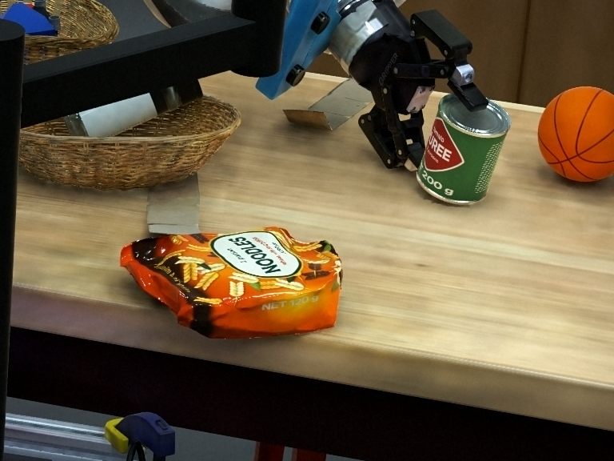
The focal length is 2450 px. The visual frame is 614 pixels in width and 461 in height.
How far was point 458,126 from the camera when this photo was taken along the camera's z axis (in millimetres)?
2120

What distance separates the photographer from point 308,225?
2.098 metres

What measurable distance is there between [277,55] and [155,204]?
2.603 ft

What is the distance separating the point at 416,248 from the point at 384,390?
20.2cm

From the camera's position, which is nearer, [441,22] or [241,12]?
[241,12]

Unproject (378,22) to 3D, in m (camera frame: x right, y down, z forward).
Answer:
(0.064, -0.187, 2.194)

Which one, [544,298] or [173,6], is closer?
[544,298]

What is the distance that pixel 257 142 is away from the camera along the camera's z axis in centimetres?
227.1

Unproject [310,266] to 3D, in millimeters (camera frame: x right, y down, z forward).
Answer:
(3, 28, 1916)

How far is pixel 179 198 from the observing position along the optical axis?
6.981 feet

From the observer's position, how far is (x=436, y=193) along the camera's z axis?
2.161 m

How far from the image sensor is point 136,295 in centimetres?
194.1

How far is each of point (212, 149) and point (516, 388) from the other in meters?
0.409

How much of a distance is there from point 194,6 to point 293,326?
16.15 inches

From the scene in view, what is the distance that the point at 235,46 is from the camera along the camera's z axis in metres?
1.307

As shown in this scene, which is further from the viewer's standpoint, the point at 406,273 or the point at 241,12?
the point at 406,273

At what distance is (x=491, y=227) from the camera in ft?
6.965
